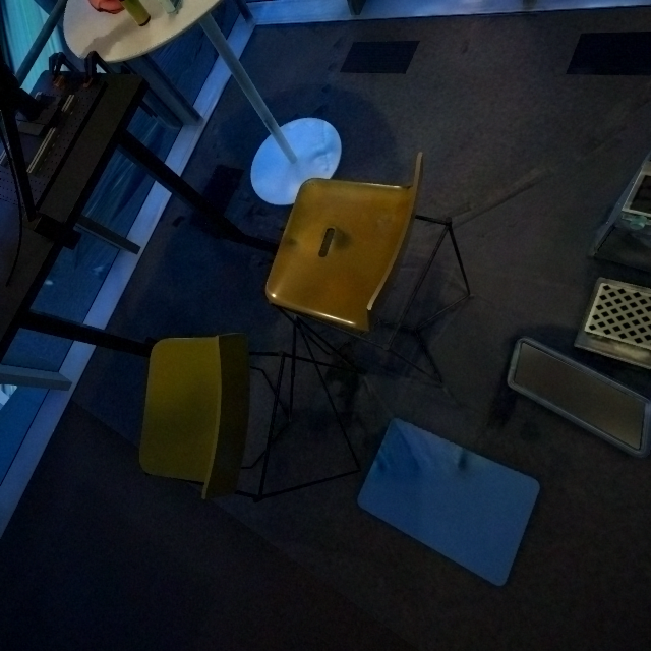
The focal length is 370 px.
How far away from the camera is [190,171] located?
2.514 metres

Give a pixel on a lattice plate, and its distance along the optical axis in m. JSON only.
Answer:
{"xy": [609, 308], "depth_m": 1.380}

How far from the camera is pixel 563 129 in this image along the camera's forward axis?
1668 millimetres

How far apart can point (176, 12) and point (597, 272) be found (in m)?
1.740

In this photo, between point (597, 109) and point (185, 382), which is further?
point (597, 109)

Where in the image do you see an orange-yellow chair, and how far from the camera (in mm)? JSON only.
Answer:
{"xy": [383, 227], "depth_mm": 1047}

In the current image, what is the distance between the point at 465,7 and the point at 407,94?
574 mm

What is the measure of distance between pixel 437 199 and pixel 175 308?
1.613 m

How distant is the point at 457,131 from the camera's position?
1.858 metres

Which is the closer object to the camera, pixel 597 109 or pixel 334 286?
pixel 334 286

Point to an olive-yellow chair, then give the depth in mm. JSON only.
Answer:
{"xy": [203, 394], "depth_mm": 1131}

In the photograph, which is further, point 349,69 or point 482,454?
point 349,69

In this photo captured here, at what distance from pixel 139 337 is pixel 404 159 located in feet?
6.119

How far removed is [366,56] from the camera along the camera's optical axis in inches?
86.91

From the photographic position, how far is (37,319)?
1.295 meters

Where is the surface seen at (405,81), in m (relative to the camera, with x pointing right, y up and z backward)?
(0.448, 1.366, -2.057)

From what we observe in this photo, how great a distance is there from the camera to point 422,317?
1674mm

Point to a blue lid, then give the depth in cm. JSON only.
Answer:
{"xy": [433, 475], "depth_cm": 145.4}

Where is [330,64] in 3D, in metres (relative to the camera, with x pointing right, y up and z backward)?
(0.029, 1.637, -2.302)

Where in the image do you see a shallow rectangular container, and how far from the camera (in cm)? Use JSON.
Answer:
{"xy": [540, 361], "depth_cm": 143.2}

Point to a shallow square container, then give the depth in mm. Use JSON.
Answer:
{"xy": [586, 343], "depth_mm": 1391}

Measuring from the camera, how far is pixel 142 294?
7.771 ft

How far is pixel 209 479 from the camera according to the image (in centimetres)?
80.7
